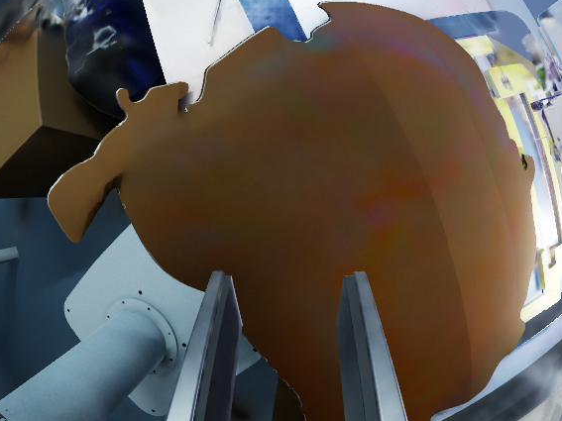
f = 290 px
The distance separating pixel (179, 272) from the fingertips is 229 mm.
The distance separating pixel (235, 247) from the fingertips is 172 mm.
The distance separating pixel (503, 193) from the fingertips is 257 mm.
